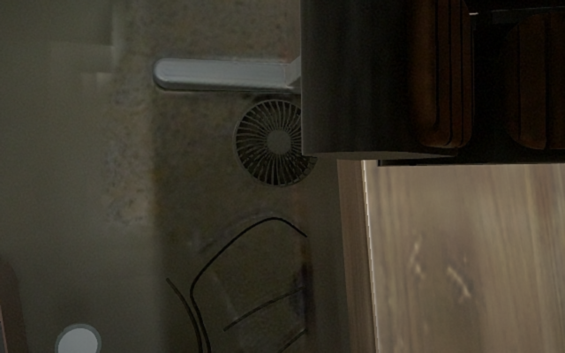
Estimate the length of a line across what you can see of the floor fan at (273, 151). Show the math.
Physical span ~ 20.7 cm
Endpoints: (257, 103), (286, 186)
Span in the image = sqrt((286 - 257)**2 + (186 - 103)**2) = 88 px
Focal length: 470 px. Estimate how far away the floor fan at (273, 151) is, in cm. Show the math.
Depth = focal length * physical span / span in the image = 470 * 20.7 / 88 = 110.6 cm
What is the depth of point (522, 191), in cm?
26.8
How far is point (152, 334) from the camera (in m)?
1.003
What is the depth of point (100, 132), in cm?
100.8
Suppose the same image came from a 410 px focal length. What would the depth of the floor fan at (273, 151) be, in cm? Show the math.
Depth = focal length * physical span / span in the image = 410 * 20.7 / 88 = 96.4 cm
